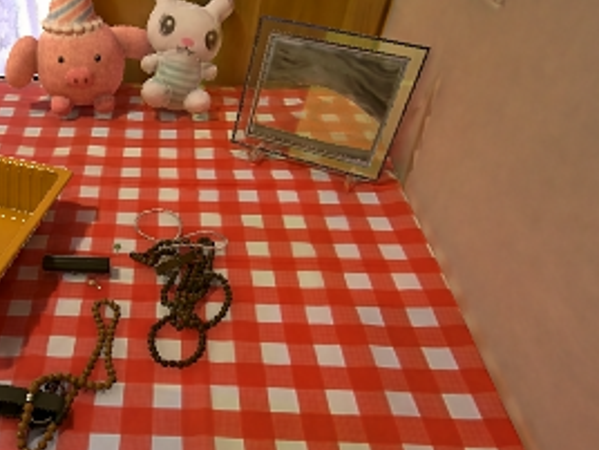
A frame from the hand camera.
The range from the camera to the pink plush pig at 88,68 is 75.8 centimeters.
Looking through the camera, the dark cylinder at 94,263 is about 53.5 centimeters away.
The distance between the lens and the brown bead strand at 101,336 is 47.6 centimeters.
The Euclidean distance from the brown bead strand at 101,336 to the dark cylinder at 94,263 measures 9.5 centimeters.
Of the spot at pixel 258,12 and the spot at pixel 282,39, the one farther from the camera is the spot at pixel 258,12.
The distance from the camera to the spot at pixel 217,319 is 53.0 centimeters.
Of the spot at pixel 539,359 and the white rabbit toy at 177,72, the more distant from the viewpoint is the white rabbit toy at 177,72.
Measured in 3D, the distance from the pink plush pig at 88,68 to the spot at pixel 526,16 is 53.0 centimeters.
